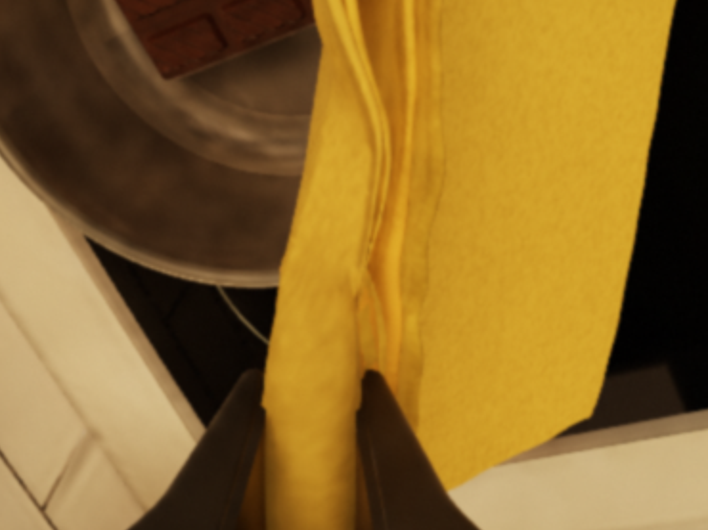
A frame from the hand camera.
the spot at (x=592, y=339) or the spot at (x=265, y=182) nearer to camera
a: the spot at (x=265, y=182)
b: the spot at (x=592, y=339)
b

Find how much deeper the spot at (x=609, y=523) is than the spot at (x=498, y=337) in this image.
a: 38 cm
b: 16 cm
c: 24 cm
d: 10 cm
b

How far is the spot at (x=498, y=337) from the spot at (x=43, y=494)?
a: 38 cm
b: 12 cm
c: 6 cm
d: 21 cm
d

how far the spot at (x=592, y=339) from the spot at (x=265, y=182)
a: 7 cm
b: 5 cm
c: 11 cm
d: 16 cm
c

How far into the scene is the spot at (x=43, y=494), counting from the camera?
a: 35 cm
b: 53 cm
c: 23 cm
a

